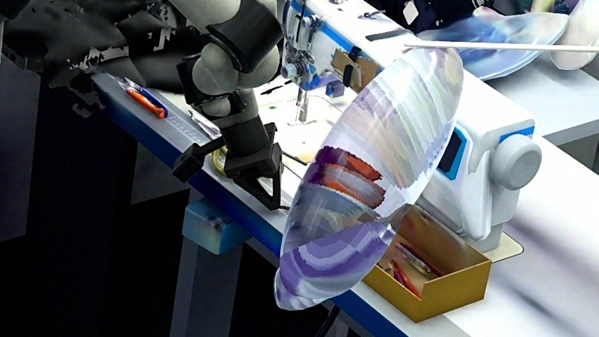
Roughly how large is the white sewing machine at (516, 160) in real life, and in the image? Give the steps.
Actual span ≈ 7.3 cm
Endpoints: (500, 185), (531, 139)
Span in the image = √((531 − 500)² + (185 − 139)²) = 55 px
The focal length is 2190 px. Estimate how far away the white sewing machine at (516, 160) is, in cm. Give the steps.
Distance = focal length × actual span / span in the image = 2190 × 7.3 / 55 = 290.7 cm
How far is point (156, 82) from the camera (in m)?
3.245
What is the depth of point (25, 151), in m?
3.649
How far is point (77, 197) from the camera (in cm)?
357.5
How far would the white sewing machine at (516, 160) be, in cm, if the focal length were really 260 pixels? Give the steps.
Distance = focal length × actual span / span in the image = 260 × 7.3 / 55 = 34.5 cm
